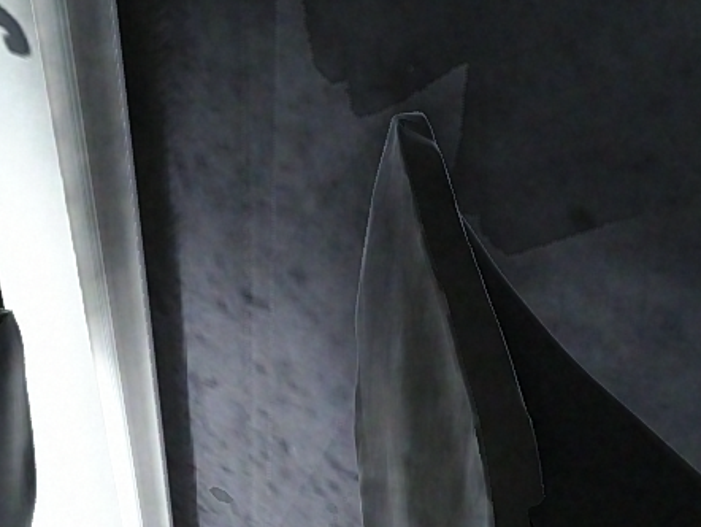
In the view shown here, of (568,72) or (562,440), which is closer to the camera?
(562,440)

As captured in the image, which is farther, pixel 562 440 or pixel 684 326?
pixel 684 326

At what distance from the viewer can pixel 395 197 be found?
7.1 cm

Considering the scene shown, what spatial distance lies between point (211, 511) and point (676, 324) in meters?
0.086

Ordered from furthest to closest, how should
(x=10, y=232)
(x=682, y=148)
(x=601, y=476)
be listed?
(x=10, y=232), (x=682, y=148), (x=601, y=476)

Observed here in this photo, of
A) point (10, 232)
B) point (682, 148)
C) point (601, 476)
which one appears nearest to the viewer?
point (601, 476)

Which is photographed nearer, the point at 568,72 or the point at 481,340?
the point at 481,340

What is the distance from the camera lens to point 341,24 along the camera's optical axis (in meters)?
0.085

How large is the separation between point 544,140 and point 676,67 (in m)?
0.012

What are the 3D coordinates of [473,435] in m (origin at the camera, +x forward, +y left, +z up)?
(0.051, -0.006, -0.008)

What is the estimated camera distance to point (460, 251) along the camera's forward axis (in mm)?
61

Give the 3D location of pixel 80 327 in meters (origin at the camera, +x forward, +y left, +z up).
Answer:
(0.130, 0.034, -0.008)

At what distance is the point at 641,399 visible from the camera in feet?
0.320

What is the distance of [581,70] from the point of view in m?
0.078

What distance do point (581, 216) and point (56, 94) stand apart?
0.044 m

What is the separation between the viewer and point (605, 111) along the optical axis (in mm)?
80

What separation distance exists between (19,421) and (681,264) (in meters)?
0.055

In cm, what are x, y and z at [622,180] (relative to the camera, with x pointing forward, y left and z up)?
(8.3, -2.1, 0.6)

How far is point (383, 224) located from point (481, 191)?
1.9 cm

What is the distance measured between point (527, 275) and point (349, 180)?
18mm

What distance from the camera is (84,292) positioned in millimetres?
98

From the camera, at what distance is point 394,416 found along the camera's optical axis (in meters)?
0.068

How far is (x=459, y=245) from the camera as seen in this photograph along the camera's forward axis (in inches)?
2.40
